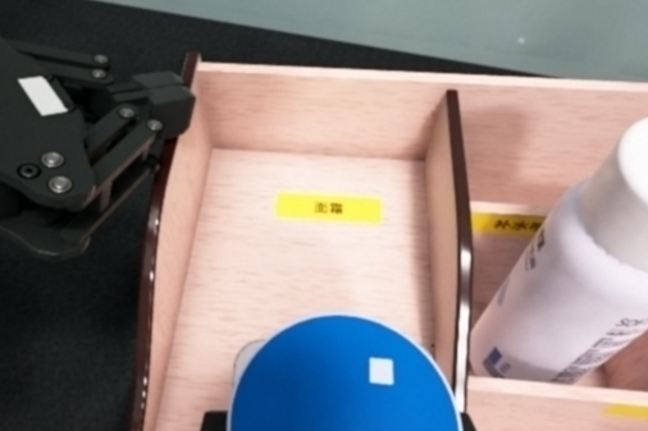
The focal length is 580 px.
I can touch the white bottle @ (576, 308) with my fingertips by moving 2.9 inches to the right, 1.2 inches up and 0.8 inches forward.
